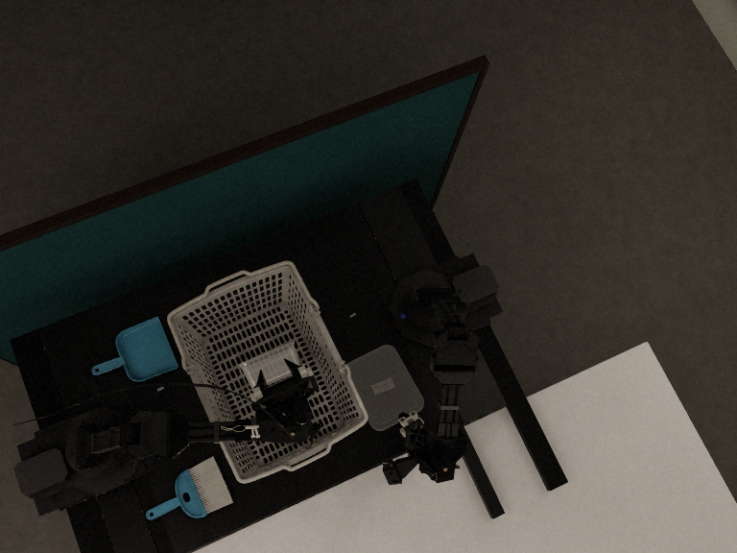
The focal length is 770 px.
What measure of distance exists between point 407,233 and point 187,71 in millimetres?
1431

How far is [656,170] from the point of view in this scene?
3093 millimetres

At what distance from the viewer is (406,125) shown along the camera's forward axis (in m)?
2.142

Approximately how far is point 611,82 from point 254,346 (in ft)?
6.603

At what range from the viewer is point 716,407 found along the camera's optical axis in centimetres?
283.1

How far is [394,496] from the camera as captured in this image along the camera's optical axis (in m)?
1.981

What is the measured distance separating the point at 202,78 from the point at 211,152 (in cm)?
32.8

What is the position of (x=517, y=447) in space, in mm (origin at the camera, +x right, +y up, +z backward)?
(395, -454, -2036)

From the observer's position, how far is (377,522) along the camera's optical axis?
6.430 ft

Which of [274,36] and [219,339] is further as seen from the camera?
[274,36]

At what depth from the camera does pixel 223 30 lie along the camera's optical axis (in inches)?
123.99

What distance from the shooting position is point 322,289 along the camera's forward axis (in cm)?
209.7

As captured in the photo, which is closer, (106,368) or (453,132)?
(106,368)

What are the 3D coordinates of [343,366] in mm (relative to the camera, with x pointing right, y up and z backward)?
(-60, -210, -1801)

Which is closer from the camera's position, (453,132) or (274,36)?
(453,132)

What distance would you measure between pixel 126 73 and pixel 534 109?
5.406 feet

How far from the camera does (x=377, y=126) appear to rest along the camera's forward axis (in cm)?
206.6
